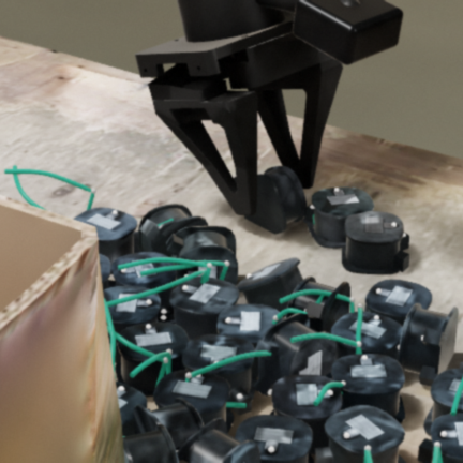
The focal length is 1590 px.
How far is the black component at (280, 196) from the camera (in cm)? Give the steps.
Actual span ≈ 3.8 cm
Edge pixels: (270, 231), (290, 168)
Span in the image = √((290 - 270)² + (231 - 168)²) = 66 px
Distance from the camera = focal length × actual span / span in the image = 1590 × 3.8 / 66 = 91.5 cm
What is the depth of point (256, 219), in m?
0.911
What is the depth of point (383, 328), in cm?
78.5
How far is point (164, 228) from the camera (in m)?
0.846
